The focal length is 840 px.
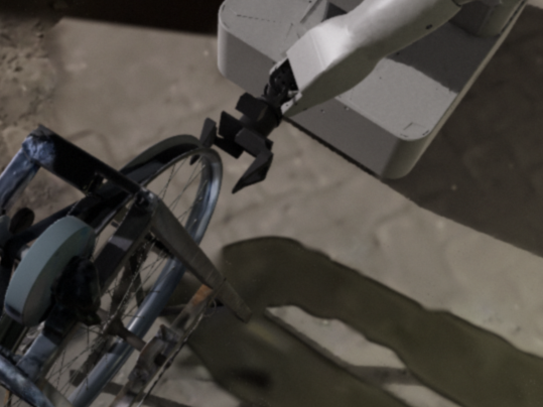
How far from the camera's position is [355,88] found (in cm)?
170.3

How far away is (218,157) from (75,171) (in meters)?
0.488

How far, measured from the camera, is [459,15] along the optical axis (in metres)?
1.734

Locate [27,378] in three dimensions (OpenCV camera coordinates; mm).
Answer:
(-236, 169, 786)

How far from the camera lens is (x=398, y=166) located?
5.843 feet

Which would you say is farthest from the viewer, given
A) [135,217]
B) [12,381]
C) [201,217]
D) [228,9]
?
[228,9]

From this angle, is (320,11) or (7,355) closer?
(7,355)

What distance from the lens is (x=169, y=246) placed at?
1.002 m

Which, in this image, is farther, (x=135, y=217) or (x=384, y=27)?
(x=384, y=27)

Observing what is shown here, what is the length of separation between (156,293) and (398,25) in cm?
64.7

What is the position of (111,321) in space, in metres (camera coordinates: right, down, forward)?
(-0.243, 0.180, 1.253)

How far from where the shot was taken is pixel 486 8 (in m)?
1.676

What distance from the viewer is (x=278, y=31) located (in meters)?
1.737

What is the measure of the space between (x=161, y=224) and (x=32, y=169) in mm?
148

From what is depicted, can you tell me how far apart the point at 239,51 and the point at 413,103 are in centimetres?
37.1

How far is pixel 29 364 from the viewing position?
80.0cm

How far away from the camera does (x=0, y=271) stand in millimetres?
817
